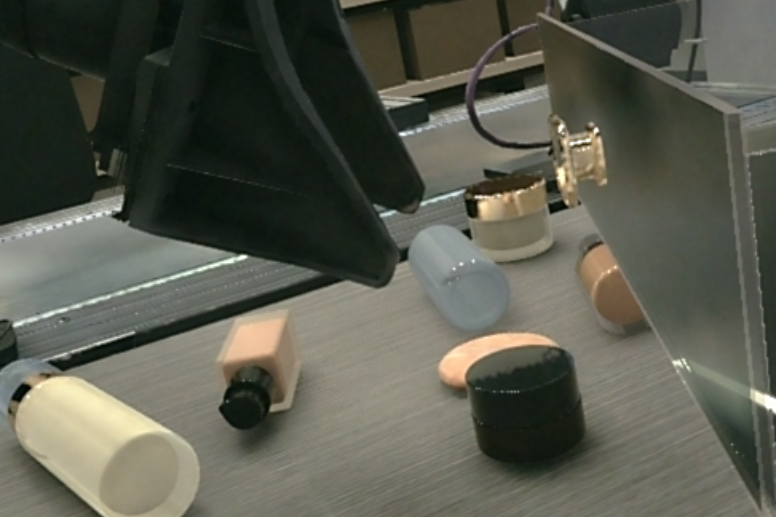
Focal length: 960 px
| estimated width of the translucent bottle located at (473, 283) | 4.0 centimetres. |
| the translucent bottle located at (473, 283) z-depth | 51.7 centimetres. |
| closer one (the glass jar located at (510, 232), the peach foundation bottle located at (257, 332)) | The peach foundation bottle. |
